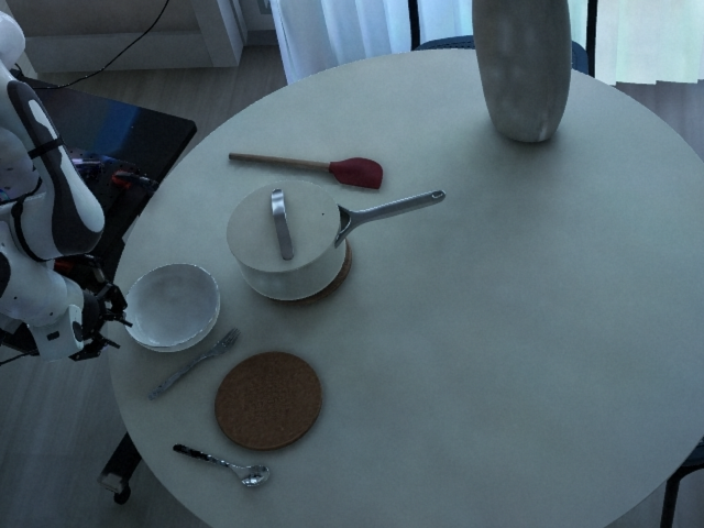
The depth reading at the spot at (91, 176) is 7.4 feet.
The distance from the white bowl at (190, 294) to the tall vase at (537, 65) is 2.4 feet.
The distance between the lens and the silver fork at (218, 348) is 6.5 feet.
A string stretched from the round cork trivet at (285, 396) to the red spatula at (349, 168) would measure 1.6 feet.
